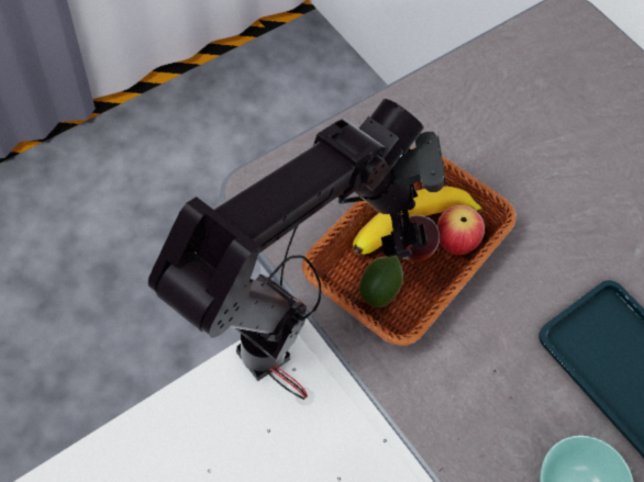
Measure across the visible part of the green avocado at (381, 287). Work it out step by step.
Physical span: about 7.1 cm
Endpoints: (381, 257), (381, 307)
Apparent span = 307 - 257 = 50 px
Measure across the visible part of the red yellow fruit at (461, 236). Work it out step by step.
Physical span: about 7.2 cm
Endpoints: (461, 205), (461, 254)
Apparent span = 254 - 205 = 49 px
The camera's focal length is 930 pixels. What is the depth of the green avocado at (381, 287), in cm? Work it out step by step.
Distance from the camera = focal length * physical span / apparent span = 930 * 7.1 / 50 = 132.1 cm
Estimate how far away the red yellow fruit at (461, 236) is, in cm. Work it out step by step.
Distance from the camera = focal length * physical span / apparent span = 930 * 7.2 / 49 = 136.7 cm
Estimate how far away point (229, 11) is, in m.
2.44
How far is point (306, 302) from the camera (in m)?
1.33
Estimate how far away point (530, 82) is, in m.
1.58
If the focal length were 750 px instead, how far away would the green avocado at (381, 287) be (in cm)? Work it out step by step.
Distance from the camera = focal length * physical span / apparent span = 750 * 7.1 / 50 = 106.5 cm
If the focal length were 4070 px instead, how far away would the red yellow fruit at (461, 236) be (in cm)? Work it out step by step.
Distance from the camera = focal length * physical span / apparent span = 4070 * 7.2 / 49 = 598.0 cm
